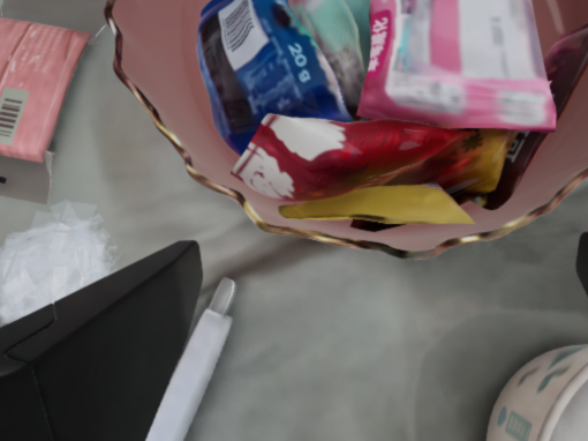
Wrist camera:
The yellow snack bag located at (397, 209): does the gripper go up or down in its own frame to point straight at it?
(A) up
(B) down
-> B
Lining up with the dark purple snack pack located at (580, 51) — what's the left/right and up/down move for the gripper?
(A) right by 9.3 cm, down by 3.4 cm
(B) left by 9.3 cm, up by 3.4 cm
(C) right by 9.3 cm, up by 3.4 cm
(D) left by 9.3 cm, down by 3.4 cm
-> C
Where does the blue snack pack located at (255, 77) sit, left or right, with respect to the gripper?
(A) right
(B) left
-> B
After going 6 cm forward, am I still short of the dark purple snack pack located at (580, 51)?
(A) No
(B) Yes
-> B
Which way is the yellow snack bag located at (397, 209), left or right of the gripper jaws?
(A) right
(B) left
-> A
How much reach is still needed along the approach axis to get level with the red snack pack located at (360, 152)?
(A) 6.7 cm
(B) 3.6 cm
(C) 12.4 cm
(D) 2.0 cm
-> A
